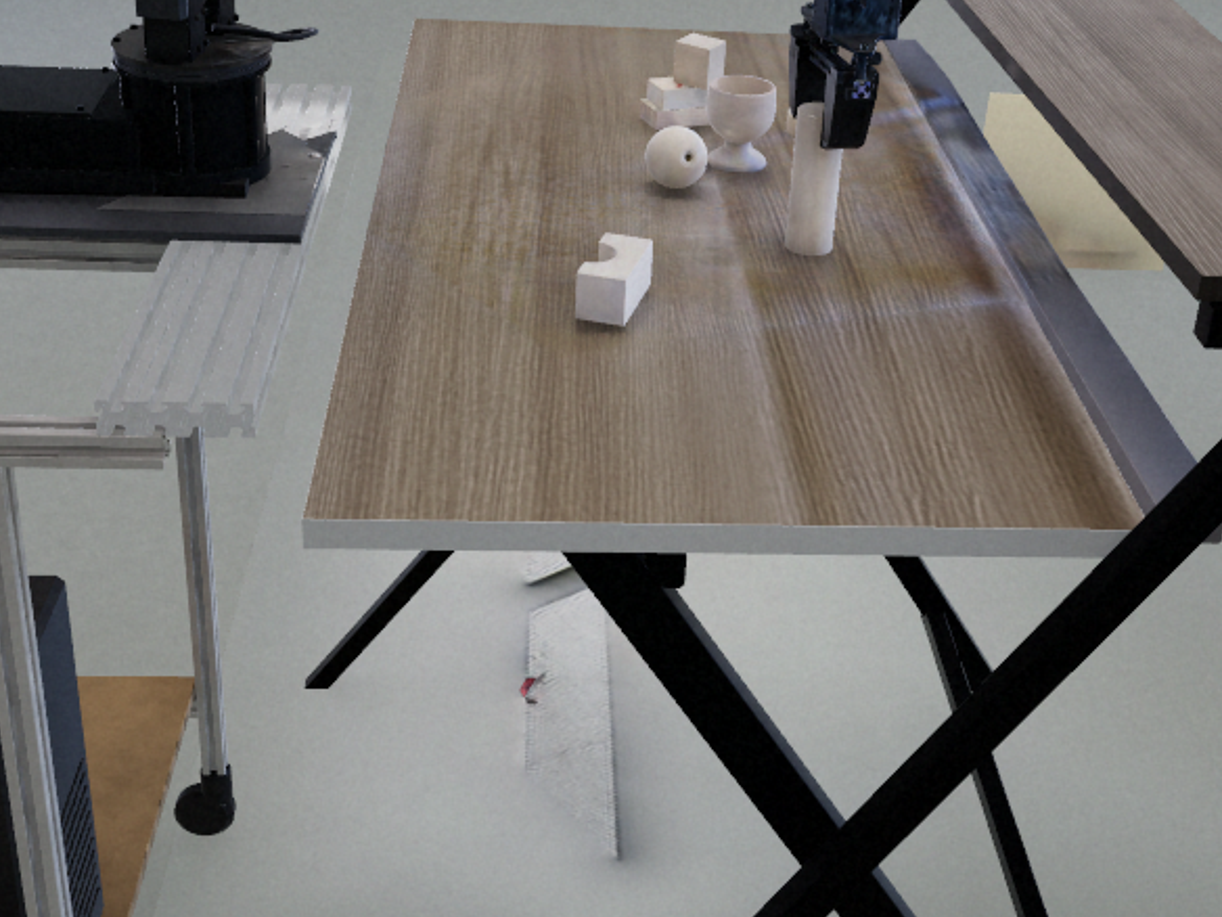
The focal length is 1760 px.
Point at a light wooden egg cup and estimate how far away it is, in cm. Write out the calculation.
Position in the image: (750, 118)
Edge pixels: (741, 75), (741, 173)
Size in the image = 173 − 75 = 98 px
Physical size ≈ 7.2 cm
Distance = focal length × physical size / size in the image = 1760 × 7.2 / 98 = 129.3 cm
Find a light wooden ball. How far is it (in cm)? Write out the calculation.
Position in the image: (681, 153)
Edge pixels: (655, 135), (698, 178)
Size in the image = √((698 − 655)² + (178 − 135)²) = 61 px
Physical size ≈ 4.1 cm
Distance = focal length × physical size / size in the image = 1760 × 4.1 / 61 = 118.3 cm
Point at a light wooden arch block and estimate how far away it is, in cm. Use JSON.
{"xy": [630, 279], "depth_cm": 99.6}
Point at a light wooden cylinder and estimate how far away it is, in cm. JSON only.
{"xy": [808, 162], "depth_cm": 108.3}
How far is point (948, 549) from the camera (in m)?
0.840
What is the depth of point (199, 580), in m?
1.500
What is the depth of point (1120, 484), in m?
0.881
